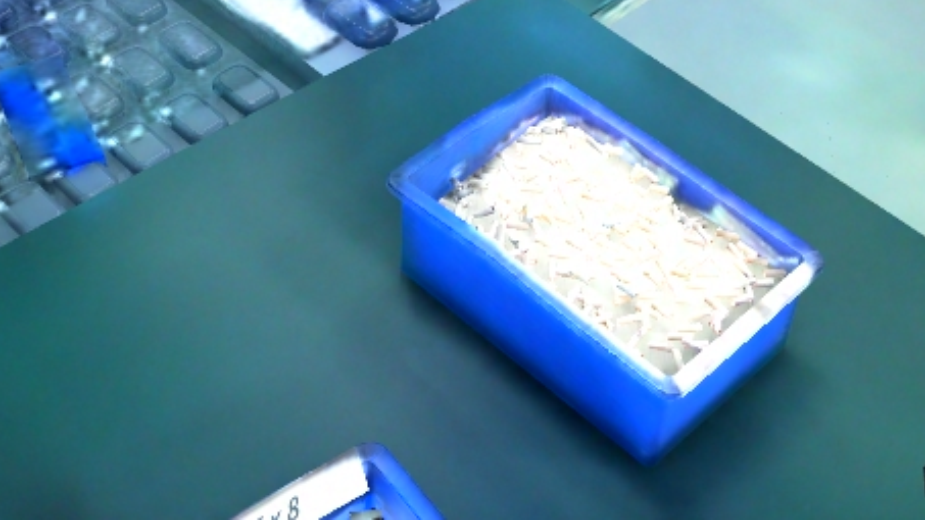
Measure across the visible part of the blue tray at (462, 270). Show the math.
Physical size ≈ 17.4 cm
Edges: (449, 132), (753, 376)
Apparent size = √((753 - 449)² + (376 - 132)²) = 390 px
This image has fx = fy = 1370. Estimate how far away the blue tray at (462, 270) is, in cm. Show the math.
Depth = focal length · physical size / apparent size = 1370 · 17.4 / 390 = 61.1 cm
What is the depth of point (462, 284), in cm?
61.7
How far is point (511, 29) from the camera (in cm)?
78.6
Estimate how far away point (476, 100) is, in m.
0.742
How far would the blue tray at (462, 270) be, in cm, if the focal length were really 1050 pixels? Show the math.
Depth = focal length · physical size / apparent size = 1050 · 17.4 / 390 = 46.8 cm
